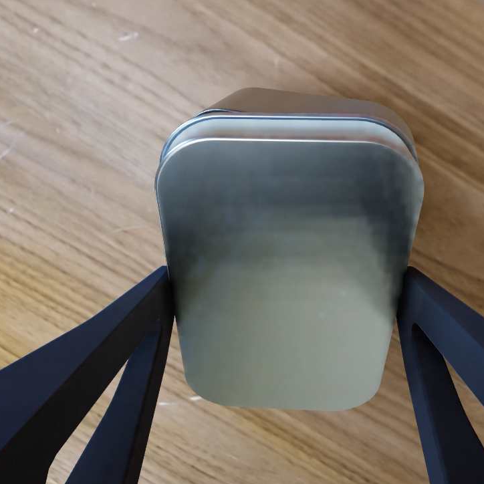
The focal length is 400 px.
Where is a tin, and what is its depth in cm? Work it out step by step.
Pixel: (297, 194)
Edges: (161, 237), (407, 266)
Apparent span = √((407 - 161)² + (266 - 237)²) = 248 px
Physical span ≈ 6.0 cm
Distance from the camera = focal length × physical span / apparent span = 400 × 6.0 / 248 = 9.7 cm
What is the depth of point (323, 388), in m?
0.124
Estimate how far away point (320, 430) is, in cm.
21.1
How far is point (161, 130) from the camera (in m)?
0.186
